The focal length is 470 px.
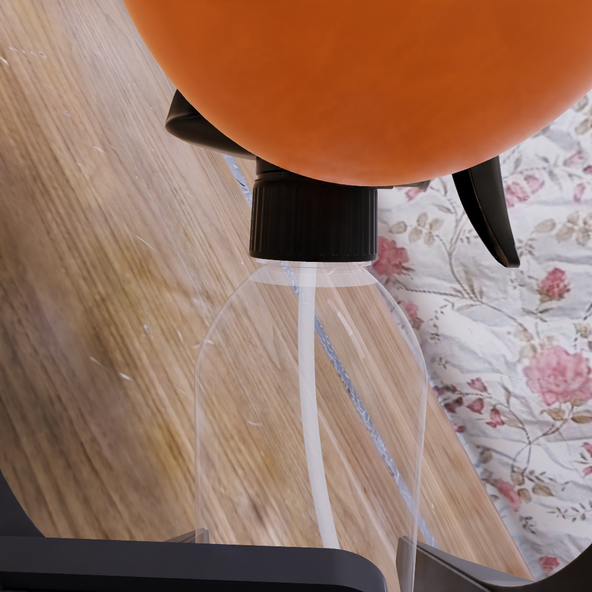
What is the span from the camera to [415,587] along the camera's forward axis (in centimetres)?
12.3

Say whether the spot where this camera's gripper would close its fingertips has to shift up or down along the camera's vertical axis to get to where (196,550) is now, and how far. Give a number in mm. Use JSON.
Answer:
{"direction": "up", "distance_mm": 58}

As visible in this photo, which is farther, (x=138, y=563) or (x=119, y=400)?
(x=119, y=400)

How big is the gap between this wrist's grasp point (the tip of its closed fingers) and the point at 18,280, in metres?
0.162

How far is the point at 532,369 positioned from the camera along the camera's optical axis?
0.605 metres

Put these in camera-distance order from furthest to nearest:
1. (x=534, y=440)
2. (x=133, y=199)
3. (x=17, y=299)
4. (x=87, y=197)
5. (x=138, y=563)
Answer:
1. (x=534, y=440)
2. (x=133, y=199)
3. (x=87, y=197)
4. (x=17, y=299)
5. (x=138, y=563)

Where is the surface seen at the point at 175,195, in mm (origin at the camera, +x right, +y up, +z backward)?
(-90, 75, -349)

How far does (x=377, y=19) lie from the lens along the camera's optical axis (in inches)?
1.59

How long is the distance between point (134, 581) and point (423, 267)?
0.633 metres

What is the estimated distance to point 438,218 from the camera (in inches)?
24.10

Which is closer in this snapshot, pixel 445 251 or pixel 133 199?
pixel 133 199

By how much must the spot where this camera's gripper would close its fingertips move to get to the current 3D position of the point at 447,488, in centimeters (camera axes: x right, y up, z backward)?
(17.0, -14.0, -38.4)

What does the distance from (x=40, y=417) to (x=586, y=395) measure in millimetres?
613

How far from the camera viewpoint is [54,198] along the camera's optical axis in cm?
24.8

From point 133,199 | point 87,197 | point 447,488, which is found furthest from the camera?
point 447,488

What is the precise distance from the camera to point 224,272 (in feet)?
1.164

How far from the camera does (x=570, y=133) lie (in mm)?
543

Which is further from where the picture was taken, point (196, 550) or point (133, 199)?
point (133, 199)

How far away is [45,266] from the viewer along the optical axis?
0.223 m

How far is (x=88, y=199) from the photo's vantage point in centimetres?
27.0

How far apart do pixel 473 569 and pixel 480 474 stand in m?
0.654

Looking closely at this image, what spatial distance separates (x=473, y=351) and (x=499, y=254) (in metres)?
0.554

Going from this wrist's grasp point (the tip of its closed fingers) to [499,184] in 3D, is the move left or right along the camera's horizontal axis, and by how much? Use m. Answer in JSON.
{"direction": "right", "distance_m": 0.045}

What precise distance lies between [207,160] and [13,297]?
0.256 m

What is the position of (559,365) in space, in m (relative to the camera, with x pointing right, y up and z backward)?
(0.333, -0.088, -0.593)

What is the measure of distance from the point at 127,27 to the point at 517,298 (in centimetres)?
53.2

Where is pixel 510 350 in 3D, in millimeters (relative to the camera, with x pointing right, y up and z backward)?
(282, -71, -615)
